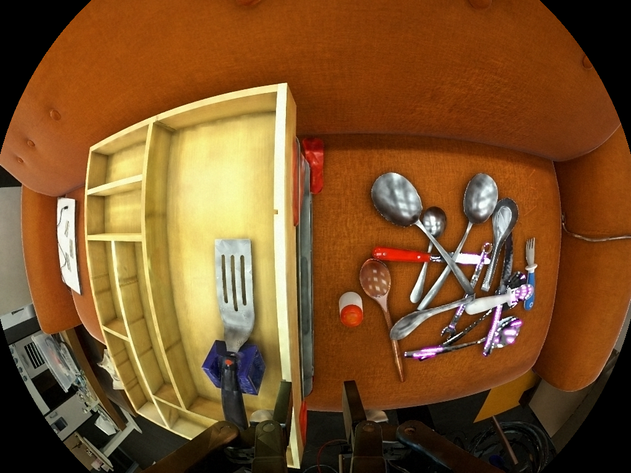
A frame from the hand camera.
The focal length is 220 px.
Which is nearer to us in this shot, the black handled turner at (233, 363) or the silver soup spoon at (397, 331)?
1: the black handled turner 2: the silver soup spoon
1
Depth estimate for the fork at (530, 254), please.
1: 26.8cm 2: 13.9cm
1
Which one is less deep in the scene, the white board at (63, 227) or the silver serving spoon at (408, 208)?
1: the silver serving spoon 2: the white board
1
I want to know how far the surface at (124, 381) is from the camera.
1: 9.9cm 2: 103.1cm 3: 21.7cm 4: 47.3cm
3
Can you measure the silver serving spoon at (408, 208) to the white board at (63, 227)?
1: 46.5cm 2: 96.1cm 3: 22.5cm 4: 10.9cm
2
Can you tell how far the surface at (137, 291) is from the camera?
1: 7.6cm 2: 22.1cm 3: 37.6cm 4: 12.9cm
2
Give me the depth of the surface at (212, 340).
1: 10.2cm 2: 21.7cm 3: 98.7cm 4: 46.3cm
2
